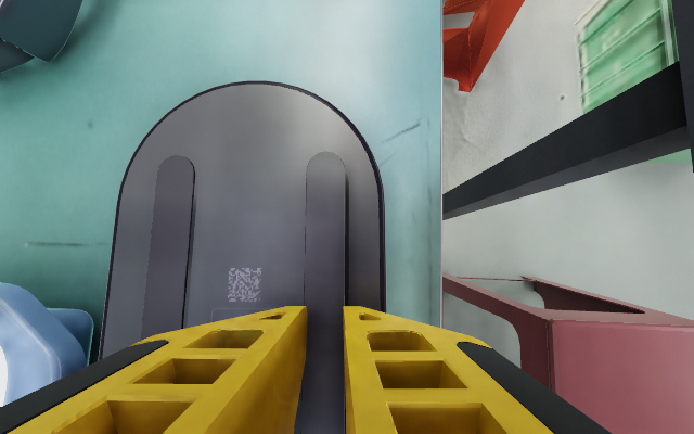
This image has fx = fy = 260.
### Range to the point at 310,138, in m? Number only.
0.088

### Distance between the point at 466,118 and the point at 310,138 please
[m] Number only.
0.999

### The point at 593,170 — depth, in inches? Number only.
9.3

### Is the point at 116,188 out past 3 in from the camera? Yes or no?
yes

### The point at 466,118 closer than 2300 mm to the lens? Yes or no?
yes

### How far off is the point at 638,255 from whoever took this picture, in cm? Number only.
86.1

